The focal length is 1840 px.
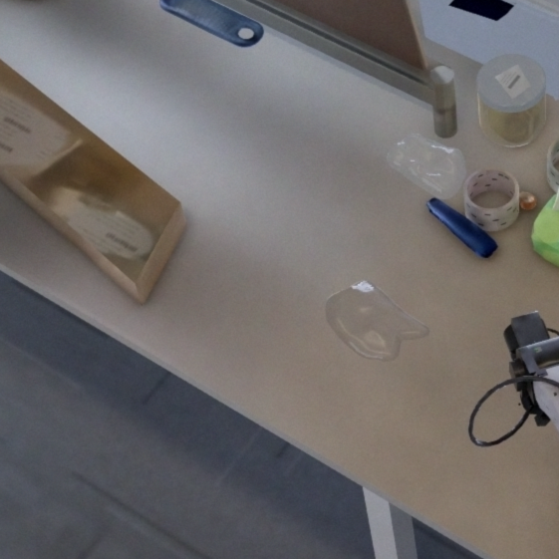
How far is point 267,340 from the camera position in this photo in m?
2.82

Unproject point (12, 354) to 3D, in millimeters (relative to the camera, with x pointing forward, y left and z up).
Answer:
(3770, 544, -152)

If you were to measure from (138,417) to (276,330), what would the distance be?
2.919 ft

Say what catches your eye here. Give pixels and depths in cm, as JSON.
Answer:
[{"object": "clear wrapper", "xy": [422, 163], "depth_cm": 294.8}, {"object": "clear plastic packaging", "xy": [351, 306], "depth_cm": 281.5}]

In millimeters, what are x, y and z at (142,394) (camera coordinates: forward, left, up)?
(3678, 271, -228)

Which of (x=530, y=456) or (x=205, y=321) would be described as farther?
(x=205, y=321)

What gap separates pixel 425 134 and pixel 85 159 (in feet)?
1.82

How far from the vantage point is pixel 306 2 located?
297.4 centimetres

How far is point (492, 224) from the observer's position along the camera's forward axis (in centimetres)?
286.4

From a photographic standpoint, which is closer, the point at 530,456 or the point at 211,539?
the point at 530,456

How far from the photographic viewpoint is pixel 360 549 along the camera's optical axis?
135.01 inches

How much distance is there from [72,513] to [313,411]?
0.96m

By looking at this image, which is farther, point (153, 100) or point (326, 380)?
point (153, 100)

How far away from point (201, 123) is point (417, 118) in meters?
0.36

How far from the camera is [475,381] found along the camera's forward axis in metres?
2.73

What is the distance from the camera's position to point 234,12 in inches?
126.05

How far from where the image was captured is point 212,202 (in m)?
2.98

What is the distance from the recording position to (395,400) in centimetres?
273.2
